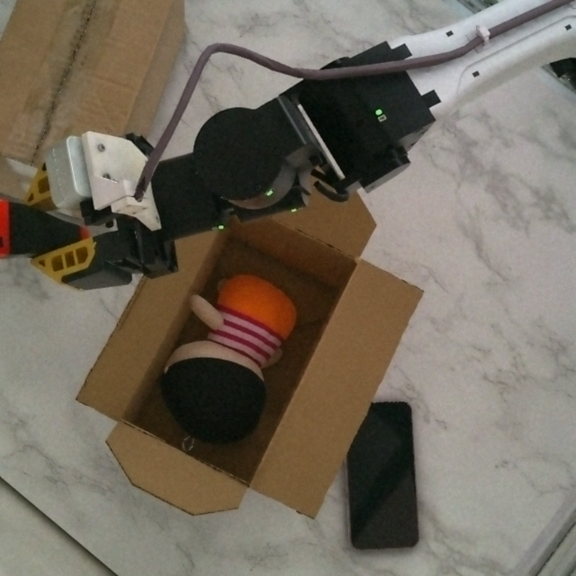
the plush doll near [206, 374] camera depth = 102.9 cm
the black phone near [388, 425]–the plush doll near [206, 374] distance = 21.5 cm
lens-to-black phone near [388, 425] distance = 112.9 cm
the spot at [65, 229] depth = 80.9 cm
closest between the spot at [61, 370] and the spot at [188, 480] = the spot at [188, 480]
proximity winner the spot at [531, 43] vs the spot at [34, 57] = the spot at [531, 43]
